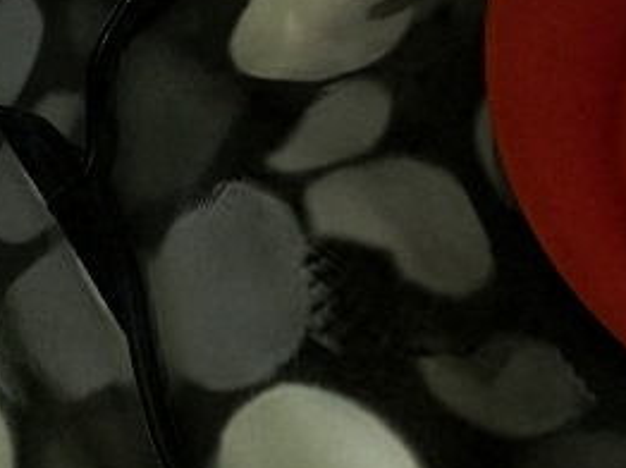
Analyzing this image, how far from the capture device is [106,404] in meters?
0.14

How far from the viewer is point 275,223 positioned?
0.13 m

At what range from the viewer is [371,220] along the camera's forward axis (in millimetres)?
123

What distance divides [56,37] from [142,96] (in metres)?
0.04

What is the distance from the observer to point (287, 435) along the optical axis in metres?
0.12

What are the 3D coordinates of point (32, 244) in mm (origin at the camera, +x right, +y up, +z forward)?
(-71, -2, 165)

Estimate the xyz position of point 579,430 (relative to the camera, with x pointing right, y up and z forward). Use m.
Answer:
(0.047, -0.034, 0.112)

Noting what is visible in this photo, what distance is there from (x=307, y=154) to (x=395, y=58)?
1.15 inches

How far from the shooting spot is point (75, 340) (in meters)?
0.15

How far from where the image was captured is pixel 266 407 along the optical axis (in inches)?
5.04

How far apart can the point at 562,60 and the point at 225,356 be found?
8.7 cm

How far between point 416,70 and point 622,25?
0.05m

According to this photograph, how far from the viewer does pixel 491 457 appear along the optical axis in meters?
0.11

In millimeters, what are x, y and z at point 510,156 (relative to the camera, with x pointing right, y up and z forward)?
(31, 12, 104)

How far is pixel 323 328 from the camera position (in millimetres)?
116

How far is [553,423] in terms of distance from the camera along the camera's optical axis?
0.374 ft
